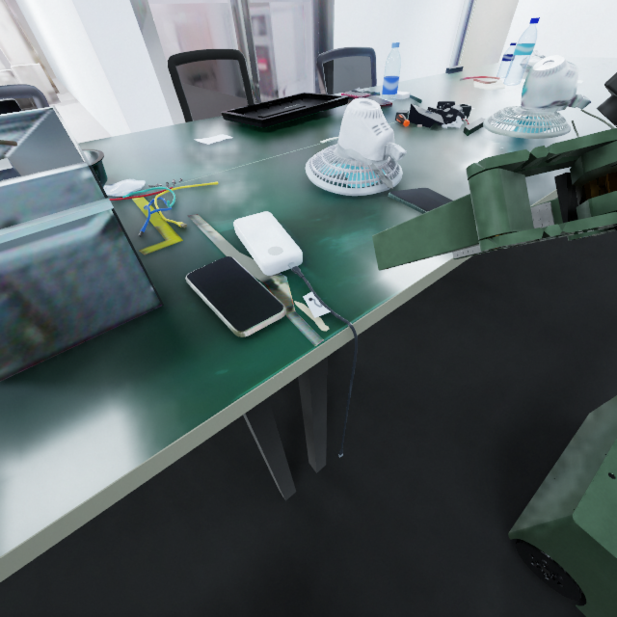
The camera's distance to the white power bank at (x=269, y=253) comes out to 41.3 centimeters.
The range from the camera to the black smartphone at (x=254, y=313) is 34.6 centimeters.
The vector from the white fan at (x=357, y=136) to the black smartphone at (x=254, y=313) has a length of 44.3 centimeters.
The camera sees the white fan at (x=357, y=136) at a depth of 56.0 centimeters.
